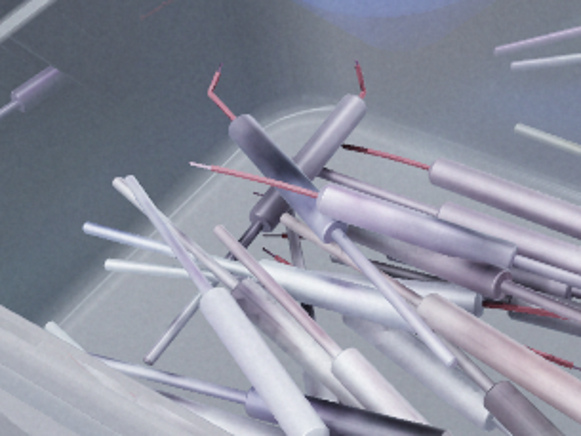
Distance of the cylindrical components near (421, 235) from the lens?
about 8.8 in

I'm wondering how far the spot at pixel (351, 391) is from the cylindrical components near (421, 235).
about 1.2 in

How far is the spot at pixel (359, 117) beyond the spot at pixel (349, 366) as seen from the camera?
about 2.0 in

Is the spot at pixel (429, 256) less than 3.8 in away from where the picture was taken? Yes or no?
no

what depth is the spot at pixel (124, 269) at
about 9.7 in

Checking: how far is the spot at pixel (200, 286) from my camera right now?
about 9.0 in

